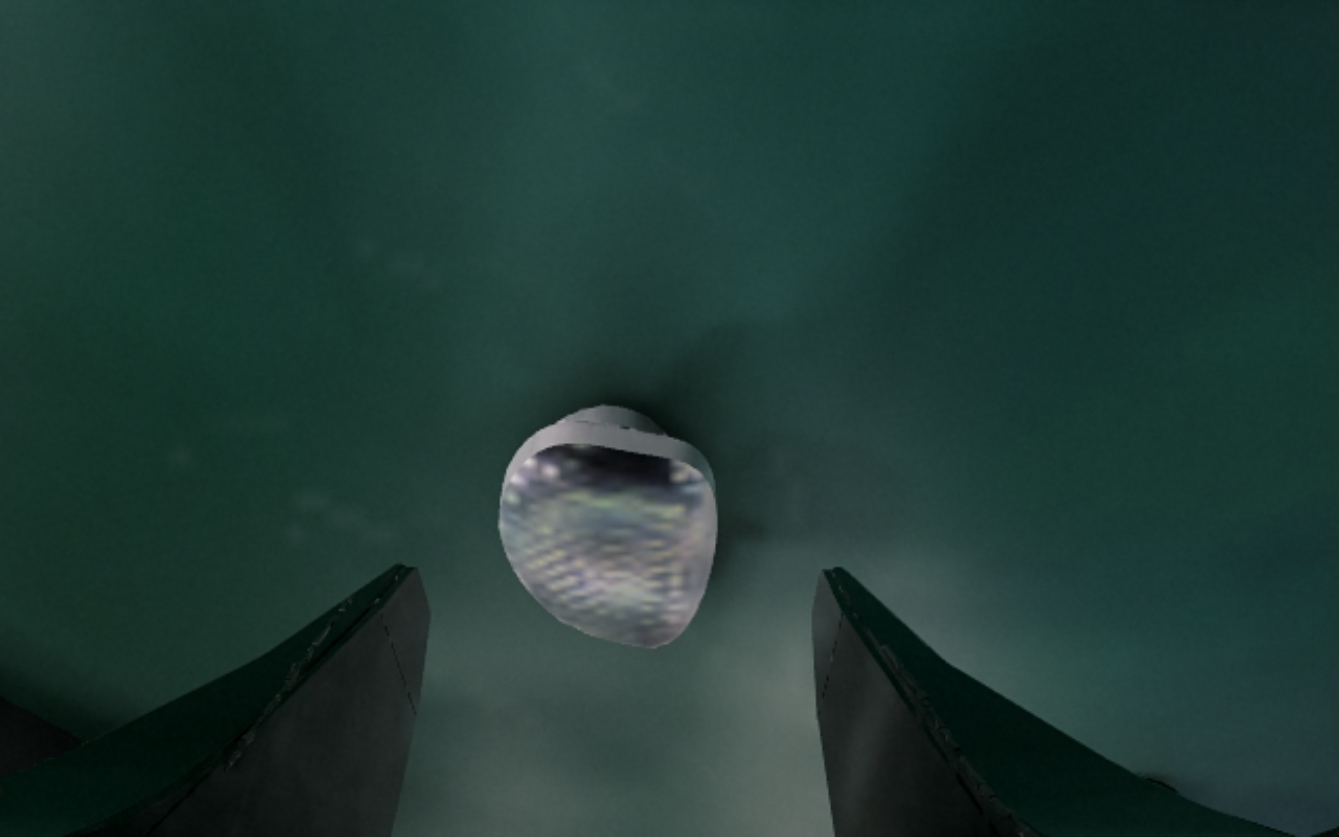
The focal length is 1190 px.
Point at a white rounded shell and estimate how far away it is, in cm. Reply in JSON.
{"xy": [603, 490], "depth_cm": 13.3}
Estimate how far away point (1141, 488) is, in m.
0.166
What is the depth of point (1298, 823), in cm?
24.7
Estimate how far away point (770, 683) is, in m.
0.209
